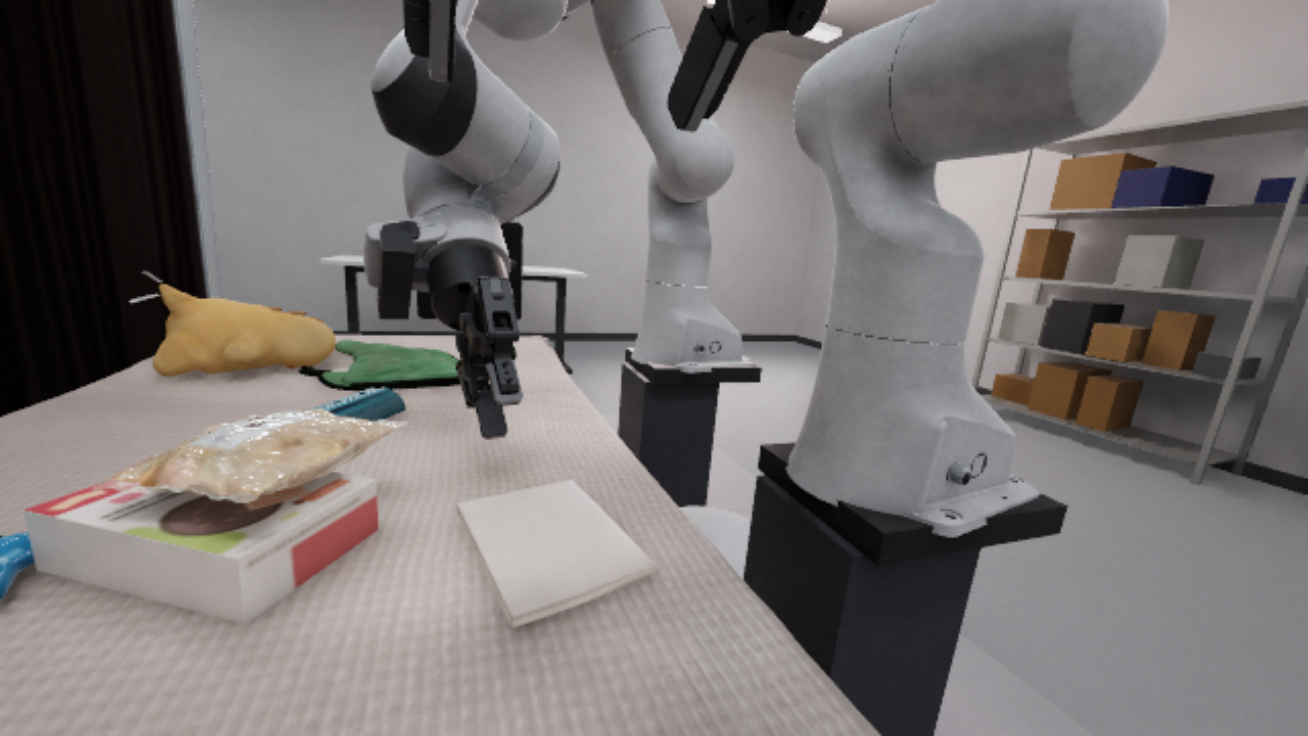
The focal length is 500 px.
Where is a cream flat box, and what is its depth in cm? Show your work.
Location: (530, 546)
Opposite edges: (483, 568), (610, 518)
Apparent span = sqrt((610 - 483)^2 + (568 - 518)^2) = 136 px
Actual span ≈ 9.9 cm
Distance = focal length * actual span / apparent span = 500 * 9.9 / 136 = 36.4 cm
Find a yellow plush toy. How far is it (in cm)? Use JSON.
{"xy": [221, 322], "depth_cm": 67.6}
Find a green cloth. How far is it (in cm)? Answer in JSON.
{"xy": [415, 375], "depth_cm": 70.4}
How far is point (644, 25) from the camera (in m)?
0.731
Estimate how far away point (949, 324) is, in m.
0.376
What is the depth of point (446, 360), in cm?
79.6
